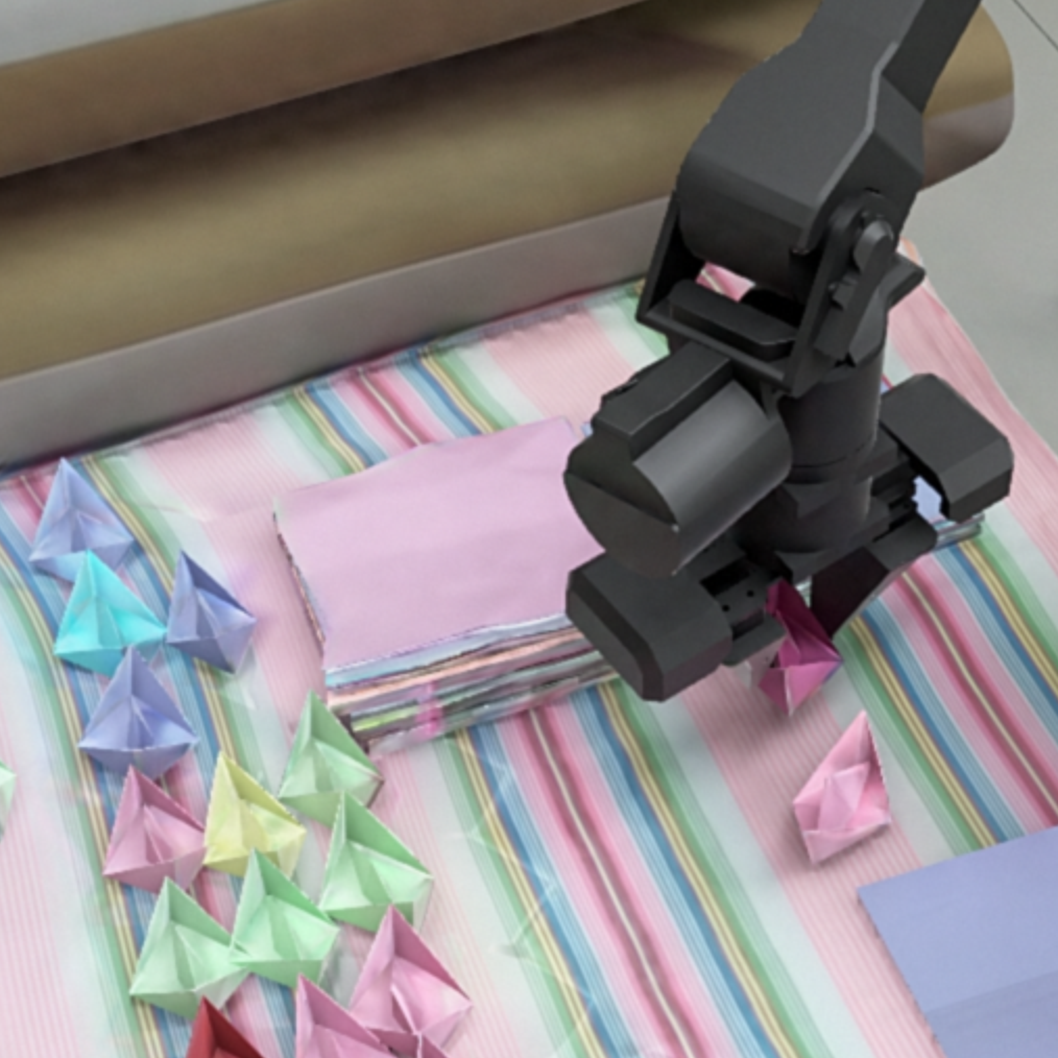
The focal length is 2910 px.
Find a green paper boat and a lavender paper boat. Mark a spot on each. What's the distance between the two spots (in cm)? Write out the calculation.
Green paper boat: at (284, 952), depth: about 115.1 cm
Lavender paper boat: at (142, 731), depth: about 124.3 cm
Offset across the image: about 11.0 cm
Depth offset = 124.3 - 115.1 = 9.2 cm
Total distance = sqrt(offset across the image^2 + depth offset^2) = sqrt(11.0^2 + 9.2^2) = 14.3 cm
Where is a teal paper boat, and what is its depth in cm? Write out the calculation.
Position in the image: (101, 647)
Edge pixels: (68, 601), (162, 639)
Size in pixels = sqrt((162 - 68)^2 + (639 - 601)^2) = 101 px
True size: about 4.8 cm
Depth = focal length * true size / size in pixels = 2910 * 4.8 / 101 = 138.3 cm
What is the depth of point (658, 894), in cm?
117.9
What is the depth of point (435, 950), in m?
1.162
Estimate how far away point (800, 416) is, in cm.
105.8
